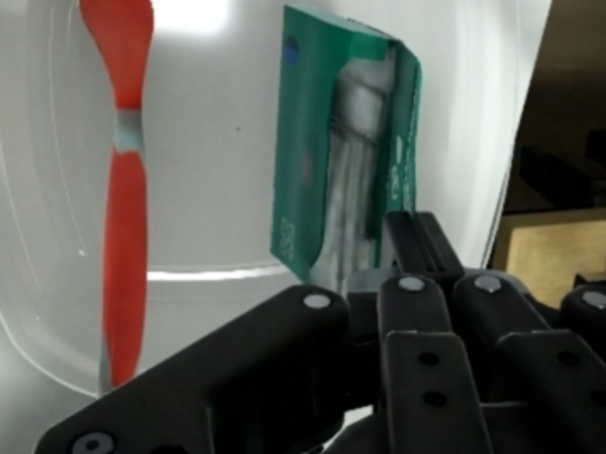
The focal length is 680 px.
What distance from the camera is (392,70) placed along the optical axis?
0.606ft

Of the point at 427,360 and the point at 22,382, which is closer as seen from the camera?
the point at 427,360

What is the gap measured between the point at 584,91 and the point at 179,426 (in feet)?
4.560

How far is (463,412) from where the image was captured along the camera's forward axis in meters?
0.086

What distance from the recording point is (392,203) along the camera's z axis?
0.625 ft

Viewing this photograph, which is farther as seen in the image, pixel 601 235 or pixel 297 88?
pixel 601 235

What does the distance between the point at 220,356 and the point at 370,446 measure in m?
0.027

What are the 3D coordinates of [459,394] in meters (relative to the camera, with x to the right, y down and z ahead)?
(0.021, 0.022, 0.089)

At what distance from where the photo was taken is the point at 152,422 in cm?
8.9

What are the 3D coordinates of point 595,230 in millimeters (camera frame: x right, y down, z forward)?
(239, 3, 553)

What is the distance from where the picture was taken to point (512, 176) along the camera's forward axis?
53.79 inches

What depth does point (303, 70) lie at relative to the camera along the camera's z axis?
213 mm

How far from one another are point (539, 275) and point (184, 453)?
20.50 inches

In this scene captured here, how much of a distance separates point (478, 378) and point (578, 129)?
1351 mm

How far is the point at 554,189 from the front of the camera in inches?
25.35

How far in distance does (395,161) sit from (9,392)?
19.5 centimetres

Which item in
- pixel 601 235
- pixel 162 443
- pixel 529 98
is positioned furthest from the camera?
pixel 529 98

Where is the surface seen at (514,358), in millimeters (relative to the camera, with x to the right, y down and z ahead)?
(31, 20, 100)

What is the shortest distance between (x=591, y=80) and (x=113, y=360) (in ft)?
4.274

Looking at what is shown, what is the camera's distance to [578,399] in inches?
3.49

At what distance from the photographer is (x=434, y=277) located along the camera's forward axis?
0.134 m

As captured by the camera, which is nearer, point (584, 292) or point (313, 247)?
point (584, 292)

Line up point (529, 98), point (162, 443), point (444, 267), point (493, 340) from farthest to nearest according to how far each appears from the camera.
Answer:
point (529, 98) → point (444, 267) → point (493, 340) → point (162, 443)
